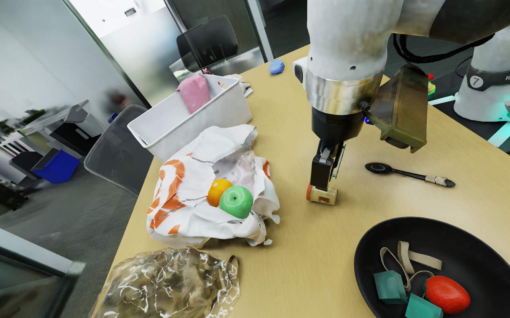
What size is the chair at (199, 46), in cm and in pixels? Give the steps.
Physical span: about 59.1 cm
Opposite edges: (179, 55), (234, 33)
Apparent span = sqrt((234 - 179)^2 + (55 - 33)^2) = 59 px
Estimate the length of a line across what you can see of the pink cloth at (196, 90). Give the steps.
Physical span: about 11.9 cm
Opposite edges: (183, 99), (207, 84)
Apparent span = sqrt((207 - 183)^2 + (99 - 84)^2) = 28 px
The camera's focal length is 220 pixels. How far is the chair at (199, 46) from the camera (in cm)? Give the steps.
Distance from the camera = focal length * physical span / apparent span = 220 * 59.1 / 59 = 220.4 cm
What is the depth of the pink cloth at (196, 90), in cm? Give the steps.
Distance from the camera = focal length * physical span / apparent span = 220 * 11.9 / 28 = 93.5 cm
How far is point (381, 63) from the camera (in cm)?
23.3
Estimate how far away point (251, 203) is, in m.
0.496
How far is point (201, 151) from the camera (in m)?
0.595
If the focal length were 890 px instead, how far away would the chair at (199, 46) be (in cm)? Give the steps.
Distance from the camera = focal length * physical span / apparent span = 890 * 59.1 / 59 = 891.5 cm
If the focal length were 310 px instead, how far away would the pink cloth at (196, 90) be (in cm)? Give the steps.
Distance from the camera = focal length * physical span / apparent span = 310 * 11.9 / 28 = 131.8 cm
